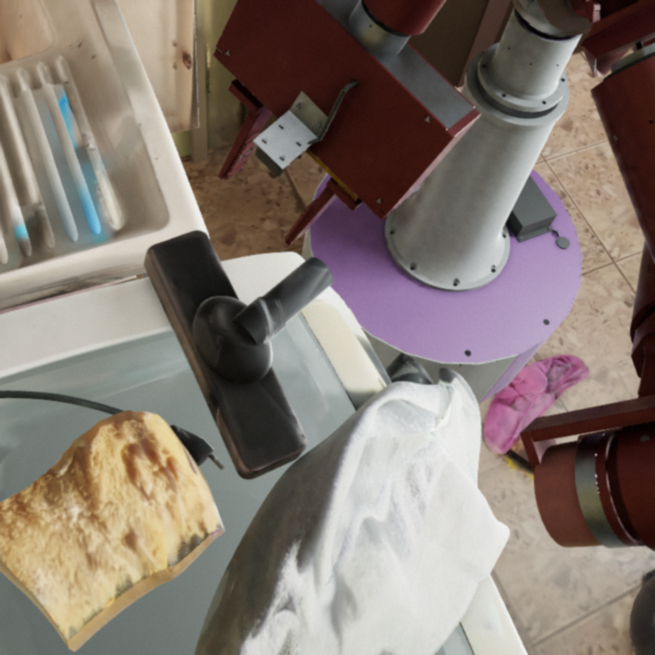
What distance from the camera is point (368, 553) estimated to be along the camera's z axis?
0.617m

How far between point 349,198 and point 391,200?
0.035 metres

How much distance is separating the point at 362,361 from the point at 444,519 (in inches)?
7.10

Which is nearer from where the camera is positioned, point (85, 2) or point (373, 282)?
point (85, 2)

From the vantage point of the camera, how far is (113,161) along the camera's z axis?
2.979ft

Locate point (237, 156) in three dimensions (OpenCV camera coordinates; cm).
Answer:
(-6.7, -12.7, 57.0)

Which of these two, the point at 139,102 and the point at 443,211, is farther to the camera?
the point at 443,211

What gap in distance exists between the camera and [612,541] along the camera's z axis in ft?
1.483

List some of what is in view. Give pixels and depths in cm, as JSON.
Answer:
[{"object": "sponge", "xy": [103, 515], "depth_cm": 57.3}, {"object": "white cloth", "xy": [391, 505], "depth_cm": 68.1}, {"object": "black power cord", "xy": [92, 403], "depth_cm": 66.3}]

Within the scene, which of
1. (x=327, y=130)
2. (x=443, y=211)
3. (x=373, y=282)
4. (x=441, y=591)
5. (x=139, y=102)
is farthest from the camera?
(x=373, y=282)

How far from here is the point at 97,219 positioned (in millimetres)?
868

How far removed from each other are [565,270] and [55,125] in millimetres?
1016

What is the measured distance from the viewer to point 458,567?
683mm

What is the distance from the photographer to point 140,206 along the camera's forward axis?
882mm

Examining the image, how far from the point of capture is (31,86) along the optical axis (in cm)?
95.1

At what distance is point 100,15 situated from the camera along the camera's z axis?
979 millimetres

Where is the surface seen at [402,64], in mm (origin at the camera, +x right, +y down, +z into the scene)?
(46, -161, 469)

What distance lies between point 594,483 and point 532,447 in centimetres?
4.7
